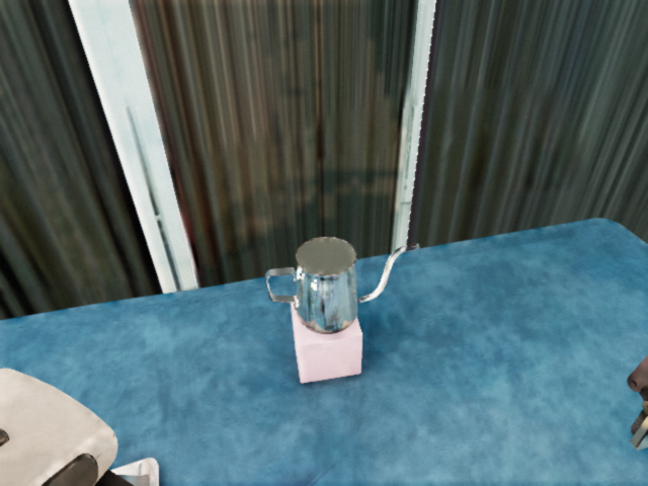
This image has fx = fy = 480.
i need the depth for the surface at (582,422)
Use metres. 0.498 m
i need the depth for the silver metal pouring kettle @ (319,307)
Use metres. 0.491 m
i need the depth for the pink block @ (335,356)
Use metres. 0.524 m
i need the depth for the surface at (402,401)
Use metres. 0.521 m
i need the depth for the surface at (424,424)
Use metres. 0.499 m
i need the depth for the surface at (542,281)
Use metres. 0.669 m
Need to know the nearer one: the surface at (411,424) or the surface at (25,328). the surface at (411,424)
